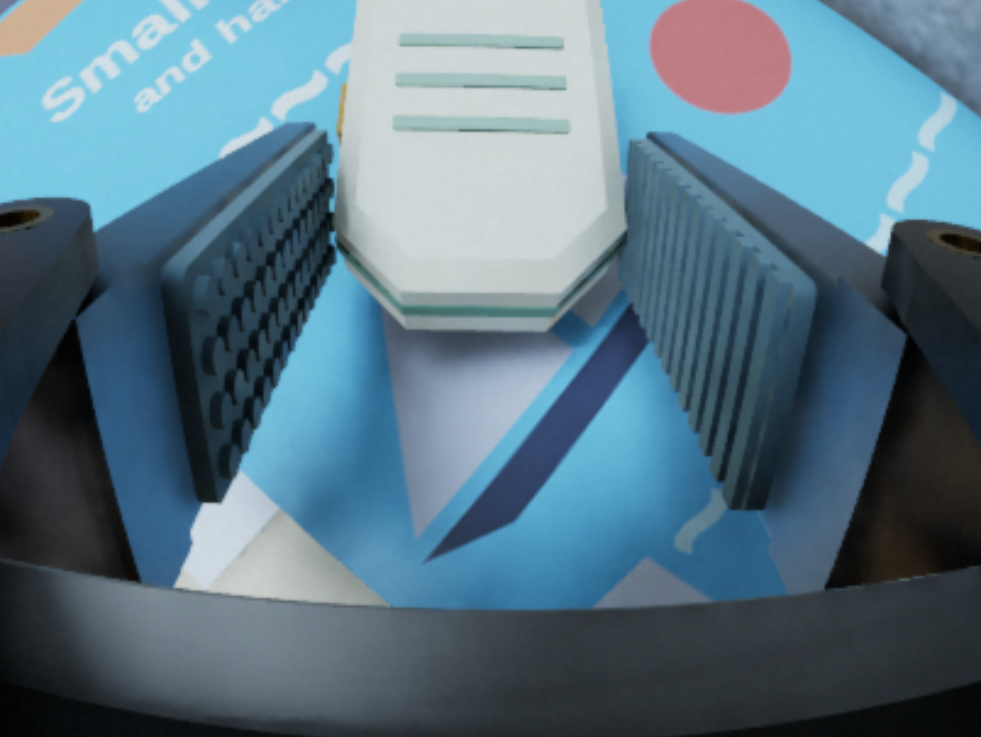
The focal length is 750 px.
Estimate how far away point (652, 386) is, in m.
0.139
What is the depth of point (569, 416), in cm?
13.6
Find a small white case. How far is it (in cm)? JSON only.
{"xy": [496, 223], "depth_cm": 10.1}
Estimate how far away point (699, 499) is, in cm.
13.0
